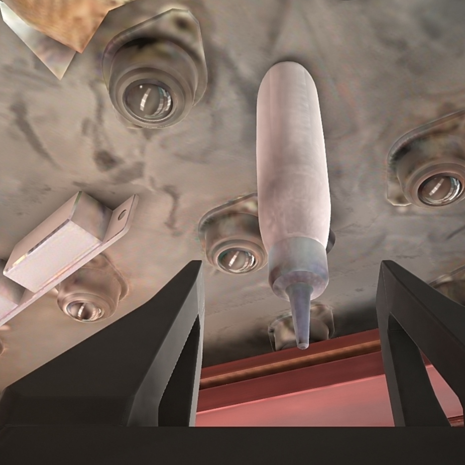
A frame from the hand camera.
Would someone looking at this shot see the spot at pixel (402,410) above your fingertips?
Nope.

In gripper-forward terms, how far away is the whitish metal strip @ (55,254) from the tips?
6.1 centimeters forward.

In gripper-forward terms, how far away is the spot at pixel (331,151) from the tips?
6.8 centimeters forward.

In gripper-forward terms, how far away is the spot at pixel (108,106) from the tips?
6.3 centimeters forward.

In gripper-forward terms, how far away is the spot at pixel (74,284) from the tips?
7.5 centimeters forward.

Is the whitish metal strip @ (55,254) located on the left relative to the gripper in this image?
yep

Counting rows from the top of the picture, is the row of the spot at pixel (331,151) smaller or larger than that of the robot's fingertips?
Smaller.

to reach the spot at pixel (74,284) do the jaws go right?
nope

